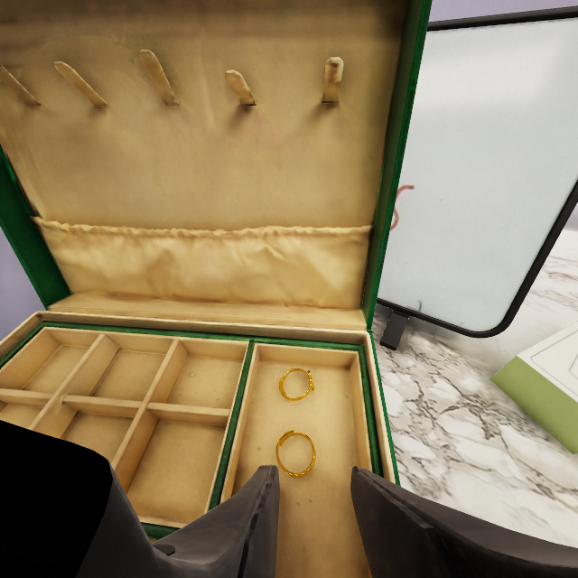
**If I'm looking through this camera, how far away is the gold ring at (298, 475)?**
about 111mm

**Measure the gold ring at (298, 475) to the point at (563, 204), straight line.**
about 228mm

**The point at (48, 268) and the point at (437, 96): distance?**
about 312mm

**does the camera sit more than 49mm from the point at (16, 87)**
yep

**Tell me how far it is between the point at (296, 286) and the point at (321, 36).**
about 123mm

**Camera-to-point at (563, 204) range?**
about 155mm

